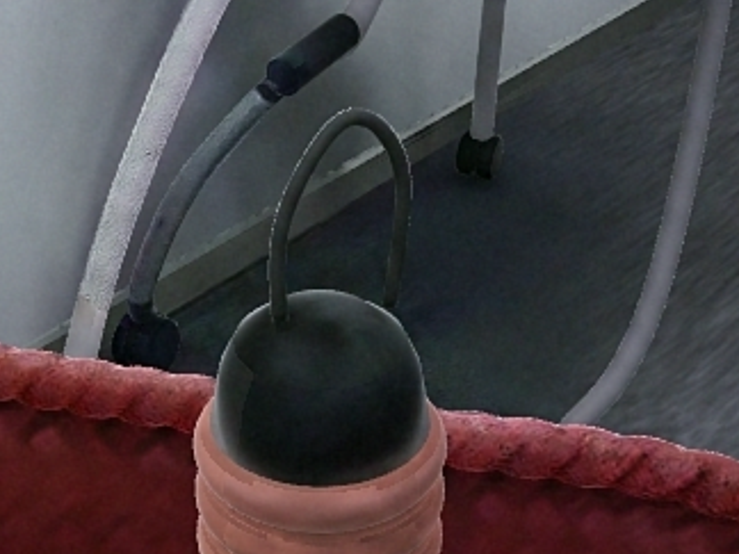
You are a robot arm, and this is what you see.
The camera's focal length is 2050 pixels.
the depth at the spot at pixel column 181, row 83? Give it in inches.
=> 81.9 inches
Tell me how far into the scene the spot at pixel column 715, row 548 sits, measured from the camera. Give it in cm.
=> 47.3 centimeters
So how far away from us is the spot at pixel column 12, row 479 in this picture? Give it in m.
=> 0.499 meters
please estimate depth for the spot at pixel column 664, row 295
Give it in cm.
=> 206.7 centimeters
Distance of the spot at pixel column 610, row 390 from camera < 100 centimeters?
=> no
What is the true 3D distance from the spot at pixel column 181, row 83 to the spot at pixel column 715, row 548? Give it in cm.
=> 165.1 centimeters
